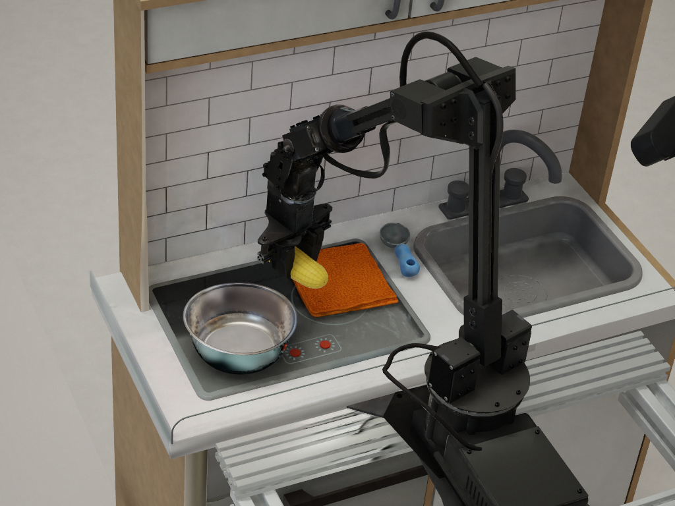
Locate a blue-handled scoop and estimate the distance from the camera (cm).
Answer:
[395,232], 185.5 cm

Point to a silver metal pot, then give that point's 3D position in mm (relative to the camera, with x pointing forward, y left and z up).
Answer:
(238, 331), at (1705, 110, -87)

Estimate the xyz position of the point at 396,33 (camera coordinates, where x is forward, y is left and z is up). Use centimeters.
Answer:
(172.4, -6.6, 24.7)

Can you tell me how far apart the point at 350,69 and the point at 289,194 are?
0.20 meters

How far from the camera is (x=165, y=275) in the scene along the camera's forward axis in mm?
1777

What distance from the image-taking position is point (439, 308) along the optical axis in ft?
5.80

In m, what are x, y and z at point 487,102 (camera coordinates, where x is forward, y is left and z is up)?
(1.313, -0.128, 0.129)

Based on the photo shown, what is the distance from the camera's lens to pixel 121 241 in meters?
1.74

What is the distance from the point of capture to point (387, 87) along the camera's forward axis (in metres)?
1.77

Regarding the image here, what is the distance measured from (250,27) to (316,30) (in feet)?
0.25

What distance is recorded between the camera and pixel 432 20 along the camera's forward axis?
5.406ft

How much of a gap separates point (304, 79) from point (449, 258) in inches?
13.14

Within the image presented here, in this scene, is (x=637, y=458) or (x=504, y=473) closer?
(x=504, y=473)

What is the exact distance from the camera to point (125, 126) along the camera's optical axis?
1.61 meters

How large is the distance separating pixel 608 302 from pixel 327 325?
33.7 cm

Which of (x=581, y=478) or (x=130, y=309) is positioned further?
(x=581, y=478)

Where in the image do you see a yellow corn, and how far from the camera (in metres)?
(314, 275), 1.642 metres

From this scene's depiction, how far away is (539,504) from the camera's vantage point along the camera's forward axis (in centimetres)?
139.9

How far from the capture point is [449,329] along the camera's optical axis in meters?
1.74

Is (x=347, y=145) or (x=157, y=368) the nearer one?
(x=347, y=145)
